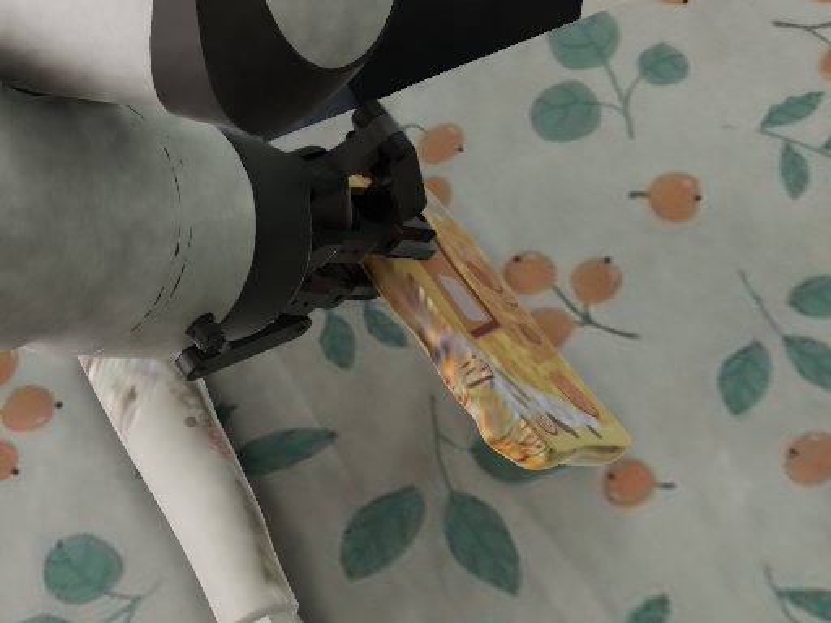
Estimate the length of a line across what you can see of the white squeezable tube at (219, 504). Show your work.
Physical size ≈ 3.5 cm
Endpoints: (172, 528), (251, 488)
Size in the image = √((251 − 172)² + (528 − 488)²) = 89 px
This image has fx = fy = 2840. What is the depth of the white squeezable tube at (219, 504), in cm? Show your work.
Depth = focal length × physical size / size in the image = 2840 × 3.5 / 89 = 111.7 cm
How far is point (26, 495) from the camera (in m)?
1.144
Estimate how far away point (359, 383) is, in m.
1.173
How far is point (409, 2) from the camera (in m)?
1.521
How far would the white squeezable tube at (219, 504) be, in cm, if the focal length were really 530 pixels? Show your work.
Depth = focal length × physical size / size in the image = 530 × 3.5 / 89 = 20.8 cm
